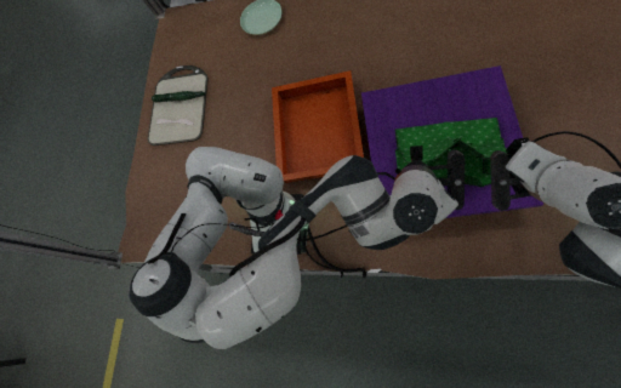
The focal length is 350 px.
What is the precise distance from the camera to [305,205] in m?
0.615

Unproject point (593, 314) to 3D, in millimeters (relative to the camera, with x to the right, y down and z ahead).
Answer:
(1217, 518, 1512)

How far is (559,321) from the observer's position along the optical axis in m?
1.530

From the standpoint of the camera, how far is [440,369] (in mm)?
1573

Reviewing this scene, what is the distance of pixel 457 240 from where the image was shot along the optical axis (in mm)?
1046

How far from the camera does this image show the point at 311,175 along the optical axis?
1.153 meters

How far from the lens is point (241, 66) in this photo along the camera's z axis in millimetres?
1439

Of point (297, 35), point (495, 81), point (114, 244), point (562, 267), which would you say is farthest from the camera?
point (114, 244)

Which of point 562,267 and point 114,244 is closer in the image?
point 562,267

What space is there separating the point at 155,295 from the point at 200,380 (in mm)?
1489

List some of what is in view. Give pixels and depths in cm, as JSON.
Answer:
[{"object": "tub", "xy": [312, 123], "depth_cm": 127.6}, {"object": "cucumber", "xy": [164, 97], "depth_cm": 143.0}, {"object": "light green plate", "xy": [262, 20], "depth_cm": 148.7}, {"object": "cutting board", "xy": [195, 106], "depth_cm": 141.5}]

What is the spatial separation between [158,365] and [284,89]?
1583 mm

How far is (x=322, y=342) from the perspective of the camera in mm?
1718

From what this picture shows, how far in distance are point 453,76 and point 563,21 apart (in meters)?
0.460

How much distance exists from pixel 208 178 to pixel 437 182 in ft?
1.613

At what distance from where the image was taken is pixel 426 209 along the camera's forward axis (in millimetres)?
567

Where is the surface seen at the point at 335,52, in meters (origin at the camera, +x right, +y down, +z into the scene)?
(0.096, -0.545, 1.356)

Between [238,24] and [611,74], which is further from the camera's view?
[238,24]
